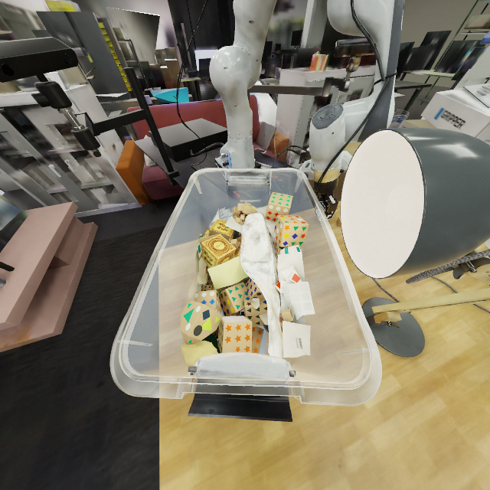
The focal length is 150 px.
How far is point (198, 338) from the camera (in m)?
0.278
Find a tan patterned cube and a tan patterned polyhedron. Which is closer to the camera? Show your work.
Tan patterned cube: at (293, 233), depth: about 34.0 cm
Tan patterned polyhedron: at (194, 316), depth: about 28.6 cm
Compare the depths: 28.6 < 34.0
Closer: tan patterned polyhedron
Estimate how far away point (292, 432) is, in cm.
31.8
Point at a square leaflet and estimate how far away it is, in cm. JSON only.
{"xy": [300, 334], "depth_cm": 30.2}
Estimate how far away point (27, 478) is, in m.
0.727
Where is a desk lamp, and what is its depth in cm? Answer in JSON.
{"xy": [439, 204], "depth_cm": 10.3}
